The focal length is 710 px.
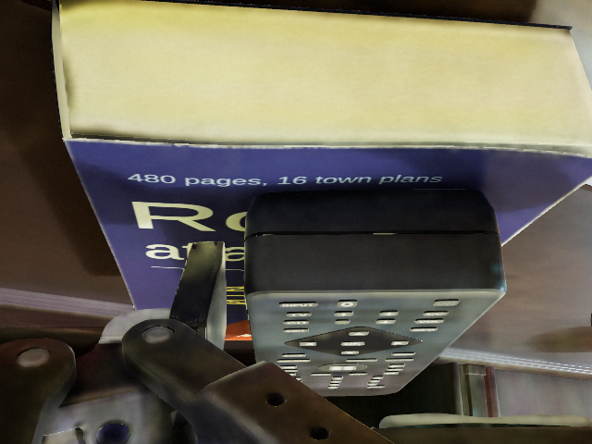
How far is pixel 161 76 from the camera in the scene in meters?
0.135

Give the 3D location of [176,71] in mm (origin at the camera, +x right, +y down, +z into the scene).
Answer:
(-23, -29, 136)

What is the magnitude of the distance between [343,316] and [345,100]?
52 mm

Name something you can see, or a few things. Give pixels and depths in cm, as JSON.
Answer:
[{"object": "remote control", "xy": [321, 314], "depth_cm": 16.0}]

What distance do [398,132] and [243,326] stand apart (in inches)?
6.42

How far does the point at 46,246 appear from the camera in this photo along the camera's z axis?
28.0cm

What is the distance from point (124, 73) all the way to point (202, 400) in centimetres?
6.8

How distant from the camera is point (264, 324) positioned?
0.168m

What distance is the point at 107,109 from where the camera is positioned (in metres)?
0.131

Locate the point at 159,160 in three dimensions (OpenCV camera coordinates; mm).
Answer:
(-26, -12, 136)

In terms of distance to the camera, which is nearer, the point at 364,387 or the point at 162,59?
the point at 162,59

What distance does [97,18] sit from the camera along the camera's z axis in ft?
0.452

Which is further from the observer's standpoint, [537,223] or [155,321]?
[537,223]

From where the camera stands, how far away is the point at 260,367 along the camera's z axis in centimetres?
9.9

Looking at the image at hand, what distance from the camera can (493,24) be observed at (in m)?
0.149

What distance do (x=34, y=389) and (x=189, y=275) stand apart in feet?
0.146

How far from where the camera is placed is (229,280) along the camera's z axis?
0.727ft
